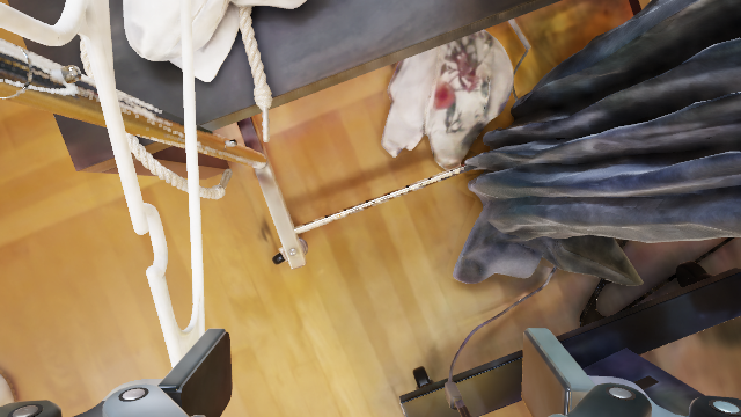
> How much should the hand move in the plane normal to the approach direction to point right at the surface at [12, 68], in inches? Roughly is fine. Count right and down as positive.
-6, -4
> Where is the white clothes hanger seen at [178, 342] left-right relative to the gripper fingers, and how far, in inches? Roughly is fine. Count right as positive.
-4
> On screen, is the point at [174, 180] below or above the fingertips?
above
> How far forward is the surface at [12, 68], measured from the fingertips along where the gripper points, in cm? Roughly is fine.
7
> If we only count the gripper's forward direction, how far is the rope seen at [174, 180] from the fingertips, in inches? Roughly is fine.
15
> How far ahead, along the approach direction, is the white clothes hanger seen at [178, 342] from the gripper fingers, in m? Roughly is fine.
0.12
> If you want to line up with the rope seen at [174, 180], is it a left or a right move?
left
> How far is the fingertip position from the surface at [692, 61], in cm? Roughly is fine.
41
